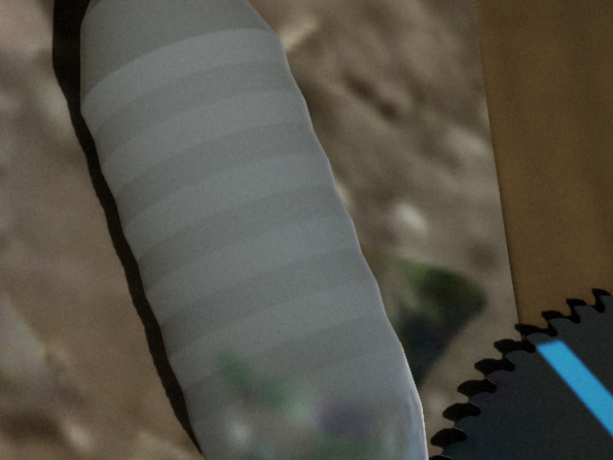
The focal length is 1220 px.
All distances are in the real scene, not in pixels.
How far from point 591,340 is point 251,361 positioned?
0.125m

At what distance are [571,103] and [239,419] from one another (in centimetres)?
16.8

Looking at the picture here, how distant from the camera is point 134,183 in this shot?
0.339 meters

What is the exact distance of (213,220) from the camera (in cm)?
32.7

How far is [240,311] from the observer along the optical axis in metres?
0.322

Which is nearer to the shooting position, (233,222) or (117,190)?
(233,222)

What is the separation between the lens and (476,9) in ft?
1.367

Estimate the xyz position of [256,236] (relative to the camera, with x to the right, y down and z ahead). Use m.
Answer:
(-0.013, 0.002, 0.325)

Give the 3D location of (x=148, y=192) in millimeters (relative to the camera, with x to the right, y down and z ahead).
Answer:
(-43, -10, 335)

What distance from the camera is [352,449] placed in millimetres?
317

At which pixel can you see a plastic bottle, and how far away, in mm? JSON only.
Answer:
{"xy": [227, 164], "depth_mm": 329}

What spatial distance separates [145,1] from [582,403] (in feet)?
0.597

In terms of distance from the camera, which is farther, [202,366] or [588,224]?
[588,224]

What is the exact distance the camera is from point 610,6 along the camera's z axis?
421mm

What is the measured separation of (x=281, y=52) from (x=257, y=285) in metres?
0.075

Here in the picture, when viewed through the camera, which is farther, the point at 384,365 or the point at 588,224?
the point at 588,224

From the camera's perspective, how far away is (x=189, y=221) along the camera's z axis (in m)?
0.329

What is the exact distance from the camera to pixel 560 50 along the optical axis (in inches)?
16.37
